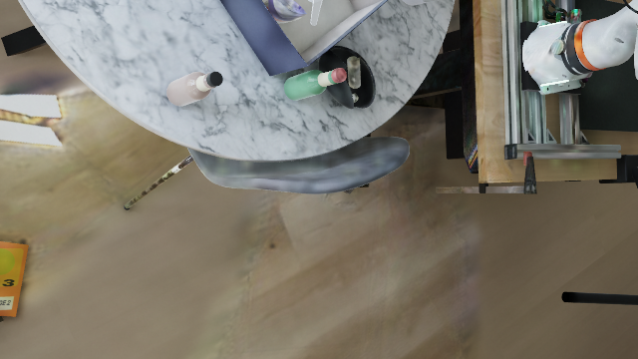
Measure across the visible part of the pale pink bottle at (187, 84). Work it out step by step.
Physical size ≈ 4.7 cm
Edge pixels: (184, 76), (195, 101)
Size in the image = √((195 − 184)² + (101 − 76)²) = 27 px
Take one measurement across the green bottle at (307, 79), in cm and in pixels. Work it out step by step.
Physical size ≈ 4.7 cm
Edge pixels: (305, 71), (313, 95)
Size in the image = √((313 − 305)² + (95 − 71)²) = 25 px
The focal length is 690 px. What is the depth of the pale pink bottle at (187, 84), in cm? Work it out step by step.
Depth = focal length × physical size / size in the image = 690 × 4.7 / 27 = 120.1 cm
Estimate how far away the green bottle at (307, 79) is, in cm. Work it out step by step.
Depth = focal length × physical size / size in the image = 690 × 4.7 / 25 = 129.7 cm
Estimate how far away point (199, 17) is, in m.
1.299
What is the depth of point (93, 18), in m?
1.195
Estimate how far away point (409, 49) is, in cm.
156.3
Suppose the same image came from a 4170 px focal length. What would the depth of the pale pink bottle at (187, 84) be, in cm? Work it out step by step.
Depth = focal length × physical size / size in the image = 4170 × 4.7 / 27 = 725.9 cm
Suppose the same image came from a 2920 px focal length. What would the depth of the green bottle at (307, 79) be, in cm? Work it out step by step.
Depth = focal length × physical size / size in the image = 2920 × 4.7 / 25 = 549.0 cm
